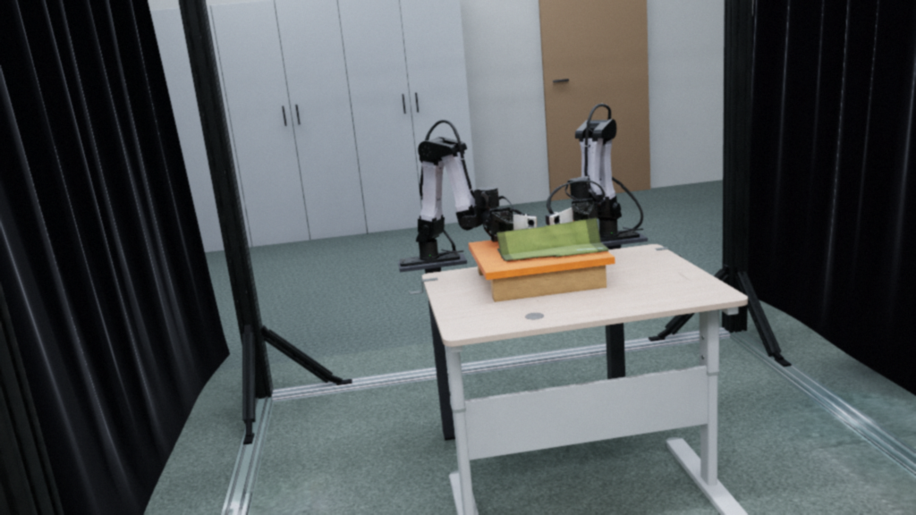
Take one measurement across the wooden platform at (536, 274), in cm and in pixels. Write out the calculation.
True size ~ 36.1 cm
Edge pixels: (477, 269), (606, 281)
Apparent size = sqrt((606 - 477)**2 + (281 - 269)**2) = 130 px
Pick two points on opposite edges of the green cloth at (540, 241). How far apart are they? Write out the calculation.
True size ~ 29.6 cm
Edge pixels: (499, 246), (599, 234)
Apparent size = sqrt((599 - 499)**2 + (246 - 234)**2) = 101 px
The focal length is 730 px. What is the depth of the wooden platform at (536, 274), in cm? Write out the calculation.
Distance = focal length * true size / apparent size = 730 * 36.1 / 130 = 202.7 cm
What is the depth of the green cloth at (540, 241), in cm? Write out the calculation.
Distance = focal length * true size / apparent size = 730 * 29.6 / 101 = 213.9 cm
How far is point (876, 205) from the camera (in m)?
2.760
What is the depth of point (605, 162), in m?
2.389
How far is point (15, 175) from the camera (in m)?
1.878
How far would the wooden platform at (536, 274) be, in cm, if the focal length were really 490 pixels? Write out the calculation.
Distance = focal length * true size / apparent size = 490 * 36.1 / 130 = 136.1 cm
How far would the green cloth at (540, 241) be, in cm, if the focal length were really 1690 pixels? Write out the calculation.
Distance = focal length * true size / apparent size = 1690 * 29.6 / 101 = 495.3 cm
